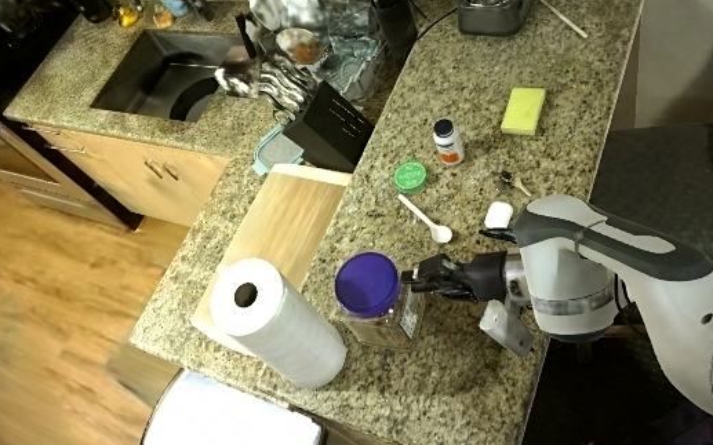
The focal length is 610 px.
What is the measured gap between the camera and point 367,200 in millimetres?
1346

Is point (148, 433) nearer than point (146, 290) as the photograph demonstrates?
Yes

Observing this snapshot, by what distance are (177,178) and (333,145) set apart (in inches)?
34.69

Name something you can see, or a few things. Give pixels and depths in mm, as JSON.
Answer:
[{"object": "knife block", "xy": [324, 149], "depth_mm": 1468}, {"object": "bottle", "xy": [450, 145], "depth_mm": 1260}, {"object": "clear container", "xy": [386, 328], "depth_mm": 1040}, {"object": "white paper towel roll", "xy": [237, 292], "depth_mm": 988}]

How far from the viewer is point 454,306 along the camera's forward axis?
1.156 meters

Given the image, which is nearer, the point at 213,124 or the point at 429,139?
the point at 429,139

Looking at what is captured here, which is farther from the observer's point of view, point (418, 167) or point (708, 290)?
point (418, 167)

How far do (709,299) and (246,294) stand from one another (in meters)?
0.676

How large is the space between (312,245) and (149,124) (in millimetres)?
811

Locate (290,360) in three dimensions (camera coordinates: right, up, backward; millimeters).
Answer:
(-113, -233, -1040)

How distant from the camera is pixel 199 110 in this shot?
7.079 ft

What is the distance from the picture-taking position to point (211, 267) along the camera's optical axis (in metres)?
1.533

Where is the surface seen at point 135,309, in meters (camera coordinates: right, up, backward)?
(-0.971, -0.382, -2.676)

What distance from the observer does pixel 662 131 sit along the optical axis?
157.4cm

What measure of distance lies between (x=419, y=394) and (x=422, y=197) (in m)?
0.415

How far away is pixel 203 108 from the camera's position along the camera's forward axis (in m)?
2.158

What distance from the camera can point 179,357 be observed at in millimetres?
1427

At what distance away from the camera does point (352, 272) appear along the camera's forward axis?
106.0 cm
